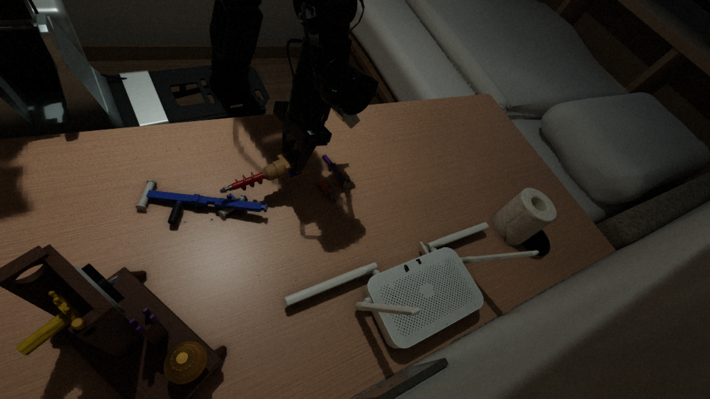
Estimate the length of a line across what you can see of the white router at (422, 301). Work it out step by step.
Physical span ~ 11.9 cm
Edges: (406, 262), (435, 333)
Span in the image = sqrt((435 - 406)**2 + (333 - 262)**2) = 77 px
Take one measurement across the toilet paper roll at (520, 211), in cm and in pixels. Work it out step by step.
Physical span ~ 8.2 cm
Edges: (512, 199), (535, 233)
Span in the image = sqrt((535 - 512)**2 + (233 - 199)**2) = 41 px
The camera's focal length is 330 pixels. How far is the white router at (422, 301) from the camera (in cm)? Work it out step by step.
Depth = focal length * physical span / span in the image = 330 * 11.9 / 77 = 51.0 cm
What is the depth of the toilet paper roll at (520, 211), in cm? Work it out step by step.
Depth = focal length * physical span / span in the image = 330 * 8.2 / 41 = 66.0 cm
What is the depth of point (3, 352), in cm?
38.7
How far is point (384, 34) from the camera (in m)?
1.483
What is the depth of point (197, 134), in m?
0.628
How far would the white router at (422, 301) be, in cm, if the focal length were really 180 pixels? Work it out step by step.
Depth = focal length * physical span / span in the image = 180 * 11.9 / 77 = 27.8 cm
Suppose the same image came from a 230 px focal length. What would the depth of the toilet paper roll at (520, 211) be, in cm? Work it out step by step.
Depth = focal length * physical span / span in the image = 230 * 8.2 / 41 = 46.0 cm
